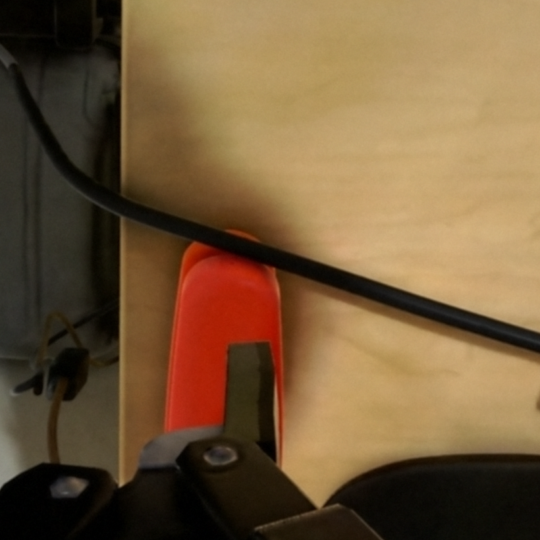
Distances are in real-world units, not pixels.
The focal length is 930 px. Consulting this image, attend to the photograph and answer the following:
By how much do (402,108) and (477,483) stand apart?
15.1 centimetres

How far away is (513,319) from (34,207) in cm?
65.4

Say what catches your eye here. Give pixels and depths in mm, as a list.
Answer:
- brown cord (60, 386): 556 mm

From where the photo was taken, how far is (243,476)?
0.11 m

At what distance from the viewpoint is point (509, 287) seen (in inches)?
13.57

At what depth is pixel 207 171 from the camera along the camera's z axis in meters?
0.32

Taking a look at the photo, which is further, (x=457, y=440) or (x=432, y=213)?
(x=457, y=440)

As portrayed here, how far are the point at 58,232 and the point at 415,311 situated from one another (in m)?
0.68

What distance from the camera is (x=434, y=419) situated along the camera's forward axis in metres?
0.37

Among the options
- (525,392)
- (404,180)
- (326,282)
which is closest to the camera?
(326,282)

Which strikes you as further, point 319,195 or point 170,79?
point 319,195

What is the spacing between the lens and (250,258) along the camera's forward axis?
30.4 cm

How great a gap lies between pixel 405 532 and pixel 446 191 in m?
0.14

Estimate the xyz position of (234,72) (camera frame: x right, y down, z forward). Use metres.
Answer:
(-0.012, -0.065, 0.305)

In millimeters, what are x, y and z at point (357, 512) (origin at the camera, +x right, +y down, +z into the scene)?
(36, 99, 381)

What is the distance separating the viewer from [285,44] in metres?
0.30

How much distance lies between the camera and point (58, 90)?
0.88 m

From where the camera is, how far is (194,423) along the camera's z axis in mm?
320
